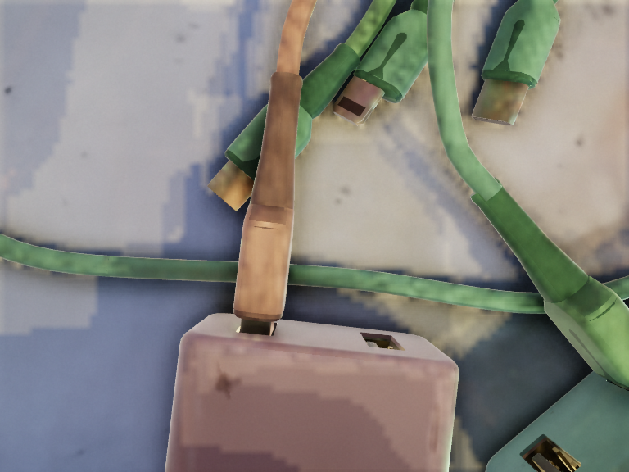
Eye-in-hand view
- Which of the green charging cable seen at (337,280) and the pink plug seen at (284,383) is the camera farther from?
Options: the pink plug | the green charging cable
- the green charging cable
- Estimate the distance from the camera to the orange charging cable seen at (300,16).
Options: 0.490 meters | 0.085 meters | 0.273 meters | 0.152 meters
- 0.085 meters
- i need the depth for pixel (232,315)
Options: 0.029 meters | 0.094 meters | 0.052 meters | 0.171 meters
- 0.094 meters
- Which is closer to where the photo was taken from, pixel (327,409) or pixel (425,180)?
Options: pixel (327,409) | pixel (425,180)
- pixel (327,409)
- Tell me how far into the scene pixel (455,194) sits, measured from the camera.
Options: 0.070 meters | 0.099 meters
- 0.099 meters
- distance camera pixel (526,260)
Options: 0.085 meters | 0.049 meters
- 0.085 meters
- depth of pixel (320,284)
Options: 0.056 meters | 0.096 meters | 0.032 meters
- 0.096 meters
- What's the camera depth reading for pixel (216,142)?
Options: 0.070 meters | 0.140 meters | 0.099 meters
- 0.099 meters
